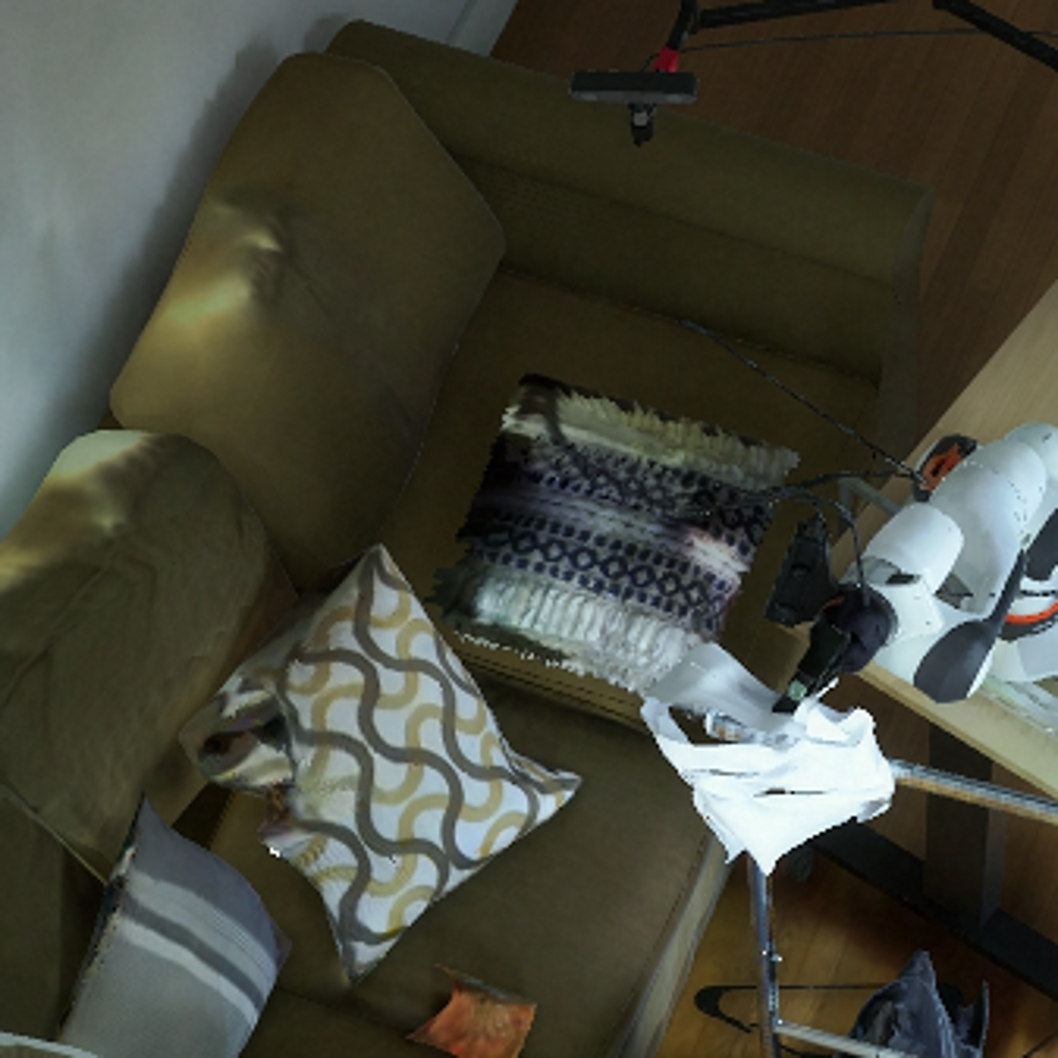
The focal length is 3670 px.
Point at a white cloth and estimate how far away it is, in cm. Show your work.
Position in the image: (852, 773)
Opposite edges: (689, 784), (828, 707)
Span in the image = sqrt((828 - 689)^2 + (784 - 707)^2) = 159 px
True span: about 17.1 cm
Distance = focal length * true span / span in the image = 3670 * 17.1 / 159 = 394.7 cm
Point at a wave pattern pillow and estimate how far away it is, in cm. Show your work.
Position in the image: (353, 723)
Opposite edges: (261, 640), (464, 878)
Span in the image = sqrt((464 - 261)^2 + (878 - 640)^2) = 313 px
True span: about 43.3 cm
Distance = focal length * true span / span in the image = 3670 * 43.3 / 313 = 507.7 cm
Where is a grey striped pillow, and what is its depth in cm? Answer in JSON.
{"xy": [186, 946], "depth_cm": 490.9}
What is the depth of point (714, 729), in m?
3.936
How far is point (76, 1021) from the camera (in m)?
4.826
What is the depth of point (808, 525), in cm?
385.4
